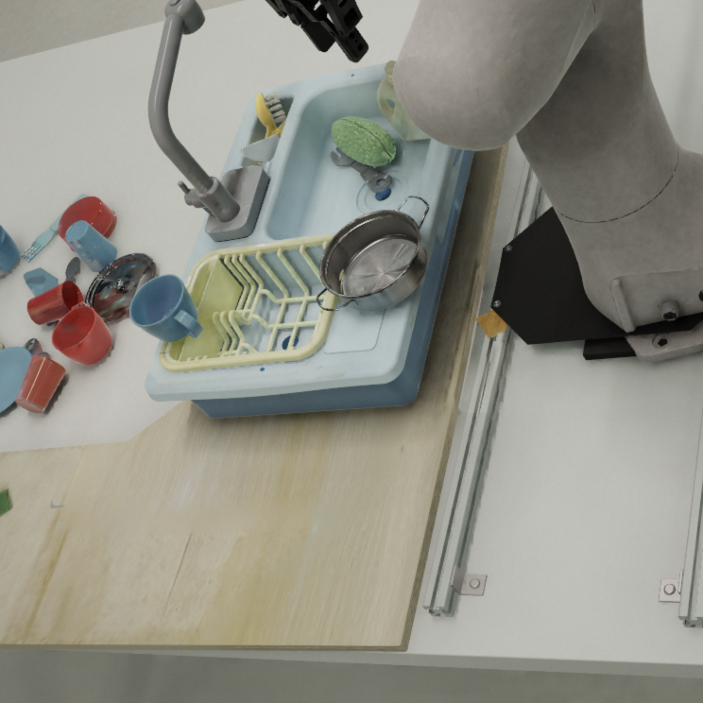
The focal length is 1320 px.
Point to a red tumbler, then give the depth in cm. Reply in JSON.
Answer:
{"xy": [62, 295], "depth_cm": 153.7}

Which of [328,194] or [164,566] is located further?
[328,194]

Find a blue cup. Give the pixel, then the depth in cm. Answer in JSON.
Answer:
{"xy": [179, 312], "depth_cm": 121.7}

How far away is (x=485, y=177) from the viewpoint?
1321 millimetres

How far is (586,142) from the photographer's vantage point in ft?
3.18

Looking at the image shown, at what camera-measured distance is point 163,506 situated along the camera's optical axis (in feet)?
4.16

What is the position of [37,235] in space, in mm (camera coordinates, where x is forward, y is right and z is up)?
(1663, -396, 146)

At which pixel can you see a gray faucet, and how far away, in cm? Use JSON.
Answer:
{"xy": [235, 211], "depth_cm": 130.0}

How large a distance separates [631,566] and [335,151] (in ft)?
1.97

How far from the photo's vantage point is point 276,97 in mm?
1391

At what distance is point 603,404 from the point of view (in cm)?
111.0

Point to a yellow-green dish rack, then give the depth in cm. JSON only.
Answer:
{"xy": [212, 306], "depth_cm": 127.9}

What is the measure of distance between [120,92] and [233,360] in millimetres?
710

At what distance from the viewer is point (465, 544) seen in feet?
3.56

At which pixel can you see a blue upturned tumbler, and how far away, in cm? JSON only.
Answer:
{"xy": [96, 260], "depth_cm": 154.2}

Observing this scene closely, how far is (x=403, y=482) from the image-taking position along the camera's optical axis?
1147 millimetres

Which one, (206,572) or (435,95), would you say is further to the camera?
(206,572)

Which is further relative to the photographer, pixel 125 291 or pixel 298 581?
pixel 125 291

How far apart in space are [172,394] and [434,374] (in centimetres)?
24.4

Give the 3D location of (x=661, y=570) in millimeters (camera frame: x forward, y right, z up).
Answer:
(999, 235, -165)

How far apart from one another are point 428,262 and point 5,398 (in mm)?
573

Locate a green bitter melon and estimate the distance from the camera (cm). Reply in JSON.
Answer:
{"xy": [371, 148], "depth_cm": 133.8}

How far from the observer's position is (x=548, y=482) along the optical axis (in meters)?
1.09
